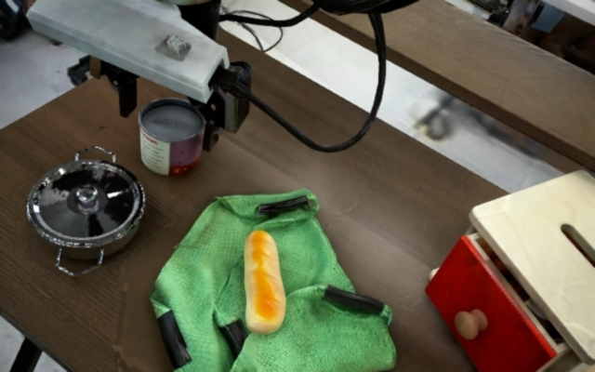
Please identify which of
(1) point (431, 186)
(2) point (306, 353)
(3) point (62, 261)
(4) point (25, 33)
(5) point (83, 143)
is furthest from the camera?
(4) point (25, 33)

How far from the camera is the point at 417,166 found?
66.1 cm

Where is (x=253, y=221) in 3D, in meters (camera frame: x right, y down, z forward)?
(-0.044, 0.035, 0.555)

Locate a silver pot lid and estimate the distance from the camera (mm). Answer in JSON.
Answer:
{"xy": [66, 211], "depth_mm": 488}

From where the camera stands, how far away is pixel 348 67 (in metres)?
1.950

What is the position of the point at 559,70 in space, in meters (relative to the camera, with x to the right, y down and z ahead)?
(0.287, -0.127, 0.615)

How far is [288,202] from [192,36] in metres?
0.220

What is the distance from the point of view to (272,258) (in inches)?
19.44

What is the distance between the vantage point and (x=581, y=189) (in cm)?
51.7

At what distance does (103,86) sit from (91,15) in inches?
11.03

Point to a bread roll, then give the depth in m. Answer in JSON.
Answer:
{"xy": [266, 290], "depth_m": 0.468}

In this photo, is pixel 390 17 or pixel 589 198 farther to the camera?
pixel 390 17

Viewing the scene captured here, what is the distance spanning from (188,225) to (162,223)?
0.025 m

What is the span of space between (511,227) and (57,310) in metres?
0.384

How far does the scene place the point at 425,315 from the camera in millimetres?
528

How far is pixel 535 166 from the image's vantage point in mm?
1804

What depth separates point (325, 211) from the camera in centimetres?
58.8

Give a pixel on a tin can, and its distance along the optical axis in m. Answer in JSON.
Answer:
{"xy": [170, 143], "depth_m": 0.542}

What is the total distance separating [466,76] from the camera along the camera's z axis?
0.572 m

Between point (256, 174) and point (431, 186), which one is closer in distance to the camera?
point (256, 174)
